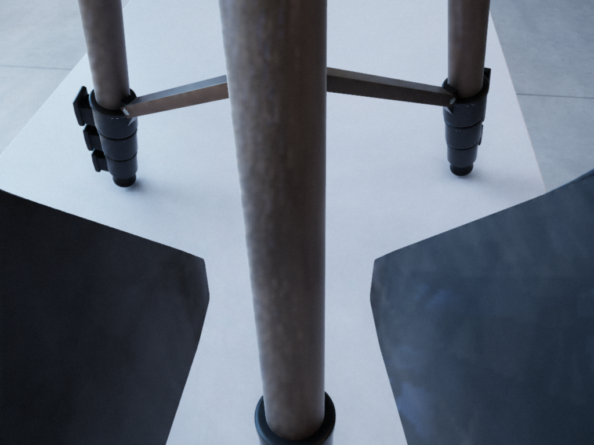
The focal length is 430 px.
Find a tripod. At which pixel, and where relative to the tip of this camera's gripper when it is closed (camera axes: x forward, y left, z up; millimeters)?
[292,221], offset (-8, -1, 12)

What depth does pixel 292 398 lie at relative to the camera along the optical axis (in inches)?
4.68

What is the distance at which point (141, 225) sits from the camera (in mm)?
294

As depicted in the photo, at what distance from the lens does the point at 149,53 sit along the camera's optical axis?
0.438 meters

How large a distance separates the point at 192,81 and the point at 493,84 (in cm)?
27.6

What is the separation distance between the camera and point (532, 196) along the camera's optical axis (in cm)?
30.2

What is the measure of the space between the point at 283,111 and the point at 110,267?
0.041 metres

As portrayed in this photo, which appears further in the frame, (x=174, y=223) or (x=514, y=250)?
(x=174, y=223)

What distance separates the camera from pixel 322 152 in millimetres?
86

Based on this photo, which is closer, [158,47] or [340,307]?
[340,307]

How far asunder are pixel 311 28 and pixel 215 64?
38.1 cm

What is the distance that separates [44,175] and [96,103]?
0.118m

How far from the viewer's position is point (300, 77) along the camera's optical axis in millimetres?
74

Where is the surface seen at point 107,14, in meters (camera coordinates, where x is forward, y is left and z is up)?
(0.195, 0.086, 0.094)

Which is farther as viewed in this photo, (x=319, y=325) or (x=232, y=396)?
(x=232, y=396)

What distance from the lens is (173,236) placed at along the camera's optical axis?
0.287m

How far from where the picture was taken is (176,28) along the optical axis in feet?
1.539

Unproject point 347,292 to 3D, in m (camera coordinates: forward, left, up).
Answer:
(0.257, -0.030, -0.042)
